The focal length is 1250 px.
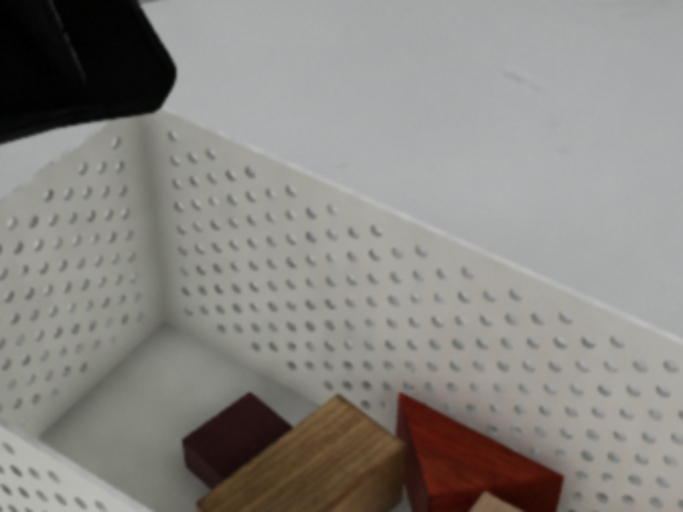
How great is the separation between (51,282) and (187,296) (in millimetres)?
60

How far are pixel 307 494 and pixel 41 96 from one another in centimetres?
14.0

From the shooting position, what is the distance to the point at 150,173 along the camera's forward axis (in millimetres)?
401

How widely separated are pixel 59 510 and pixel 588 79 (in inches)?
13.58

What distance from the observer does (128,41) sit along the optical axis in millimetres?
304

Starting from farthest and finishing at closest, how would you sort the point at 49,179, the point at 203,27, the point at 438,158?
the point at 203,27, the point at 438,158, the point at 49,179

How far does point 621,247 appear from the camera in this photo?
48.4 cm

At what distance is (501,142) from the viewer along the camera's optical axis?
53.0 centimetres

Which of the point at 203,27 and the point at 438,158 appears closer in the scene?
the point at 438,158

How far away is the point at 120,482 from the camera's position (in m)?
0.395

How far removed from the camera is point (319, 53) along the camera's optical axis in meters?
0.576

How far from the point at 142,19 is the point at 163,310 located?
0.162 meters

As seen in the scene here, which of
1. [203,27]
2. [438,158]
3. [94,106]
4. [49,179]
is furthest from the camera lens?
[203,27]

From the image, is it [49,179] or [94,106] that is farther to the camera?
[49,179]

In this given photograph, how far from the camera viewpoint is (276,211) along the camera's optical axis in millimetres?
375

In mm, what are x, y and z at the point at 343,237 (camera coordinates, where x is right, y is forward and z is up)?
(1, 364, 5)

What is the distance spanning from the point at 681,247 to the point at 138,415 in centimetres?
21.7

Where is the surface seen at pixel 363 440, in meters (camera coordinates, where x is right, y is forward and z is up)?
(0.007, 0.372, -0.055)

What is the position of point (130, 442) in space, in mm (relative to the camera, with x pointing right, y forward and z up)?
(-69, 407, -61)

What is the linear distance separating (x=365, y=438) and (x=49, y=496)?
0.107m

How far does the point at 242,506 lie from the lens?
0.354 metres

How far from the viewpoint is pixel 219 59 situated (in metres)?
0.572

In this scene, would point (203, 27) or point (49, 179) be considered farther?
point (203, 27)
